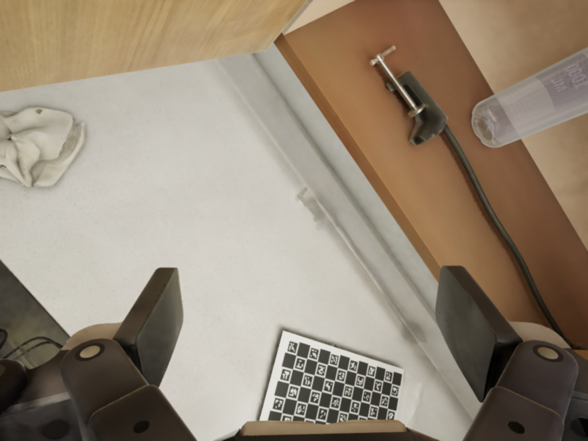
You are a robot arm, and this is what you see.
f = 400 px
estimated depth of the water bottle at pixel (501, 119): 0.531 metres
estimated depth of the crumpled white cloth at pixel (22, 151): 0.674 metres
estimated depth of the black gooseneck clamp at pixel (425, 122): 0.481 metres
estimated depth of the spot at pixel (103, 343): 0.089 metres
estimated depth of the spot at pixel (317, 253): 1.015 metres
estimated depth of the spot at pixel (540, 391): 0.077 metres
